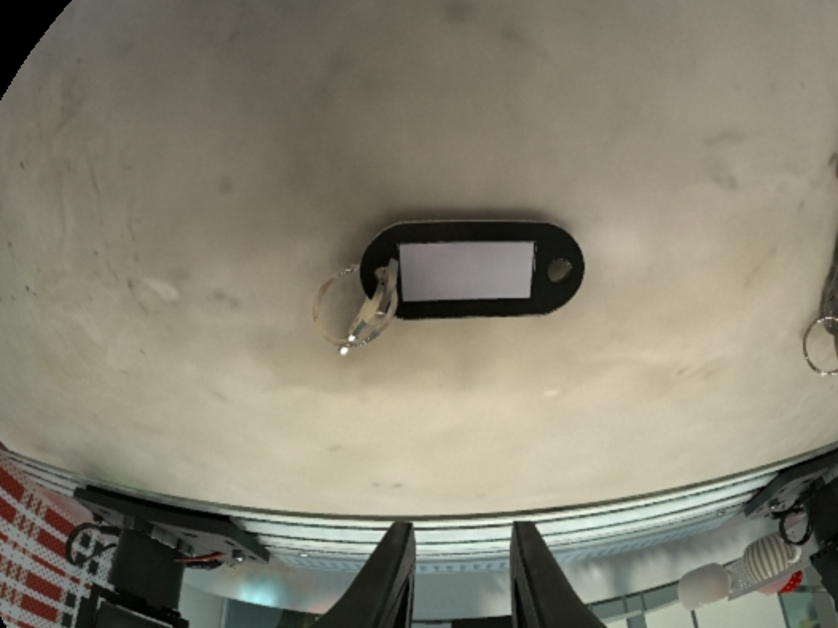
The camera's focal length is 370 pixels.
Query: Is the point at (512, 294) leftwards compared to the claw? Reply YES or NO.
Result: NO
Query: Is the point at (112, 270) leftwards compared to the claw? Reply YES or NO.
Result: YES
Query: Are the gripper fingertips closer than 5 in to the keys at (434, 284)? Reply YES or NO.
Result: YES
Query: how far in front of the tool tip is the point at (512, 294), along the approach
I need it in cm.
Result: 1.9 cm
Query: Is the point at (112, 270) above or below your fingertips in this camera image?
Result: above
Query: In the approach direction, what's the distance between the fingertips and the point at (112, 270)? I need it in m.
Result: 0.012 m
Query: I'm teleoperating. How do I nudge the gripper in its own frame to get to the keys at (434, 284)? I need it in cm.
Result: 0.6 cm to the left; 6.4 cm up; 1.7 cm forward
